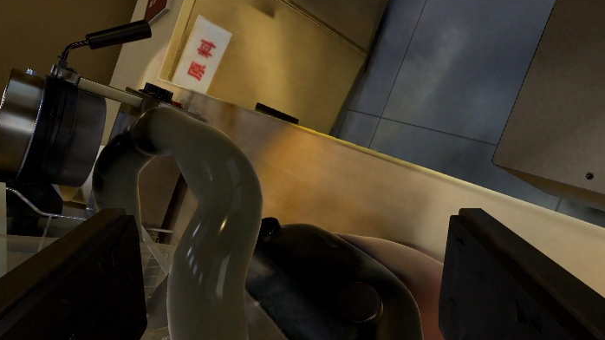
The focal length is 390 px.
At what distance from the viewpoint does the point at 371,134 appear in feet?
4.47

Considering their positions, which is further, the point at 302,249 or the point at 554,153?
the point at 554,153

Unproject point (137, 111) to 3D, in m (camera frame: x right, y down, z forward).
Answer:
(-0.322, -0.114, 0.759)

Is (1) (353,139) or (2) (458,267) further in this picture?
(1) (353,139)

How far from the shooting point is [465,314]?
63 millimetres

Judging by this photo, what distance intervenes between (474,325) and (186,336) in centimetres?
8.0

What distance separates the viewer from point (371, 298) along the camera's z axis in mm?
194

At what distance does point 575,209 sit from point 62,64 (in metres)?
1.07

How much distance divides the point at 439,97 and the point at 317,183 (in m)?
0.86

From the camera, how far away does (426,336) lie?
22.6cm

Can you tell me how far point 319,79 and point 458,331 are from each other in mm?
1304

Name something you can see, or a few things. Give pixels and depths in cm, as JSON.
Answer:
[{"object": "dark red booklet", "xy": [155, 3], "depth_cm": 116.4}, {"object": "white paper sign", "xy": [207, 54], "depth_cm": 108.0}]

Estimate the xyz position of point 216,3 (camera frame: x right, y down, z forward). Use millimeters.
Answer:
(-234, -453, 1056)

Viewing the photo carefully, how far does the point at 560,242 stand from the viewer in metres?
0.27

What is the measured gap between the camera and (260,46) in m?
1.17

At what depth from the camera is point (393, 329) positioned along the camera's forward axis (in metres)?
0.20

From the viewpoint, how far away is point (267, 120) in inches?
23.00
